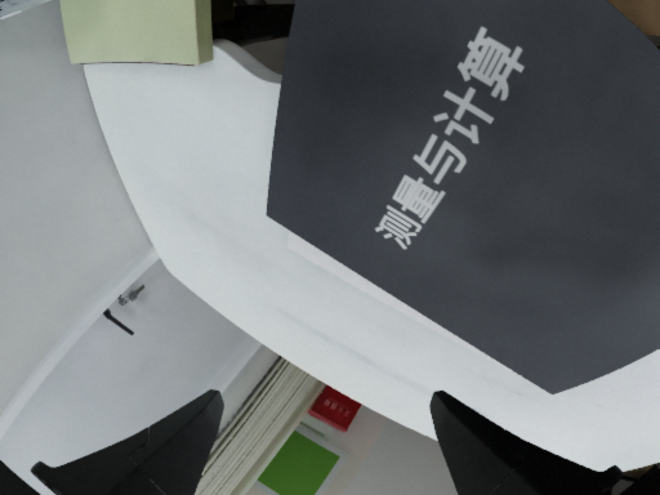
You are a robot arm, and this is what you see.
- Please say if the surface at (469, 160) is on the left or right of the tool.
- right
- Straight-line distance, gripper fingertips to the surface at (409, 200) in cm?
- roughly 9.3 centimeters
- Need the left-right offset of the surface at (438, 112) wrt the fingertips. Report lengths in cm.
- 4.1 centimeters to the right
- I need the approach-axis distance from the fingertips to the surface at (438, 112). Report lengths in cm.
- roughly 2.7 centimeters
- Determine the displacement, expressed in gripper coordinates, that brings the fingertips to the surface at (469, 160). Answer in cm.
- 5.5 centimeters to the right, 9.0 centimeters up and 2.7 centimeters forward
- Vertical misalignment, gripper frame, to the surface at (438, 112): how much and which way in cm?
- 10.7 centimeters up
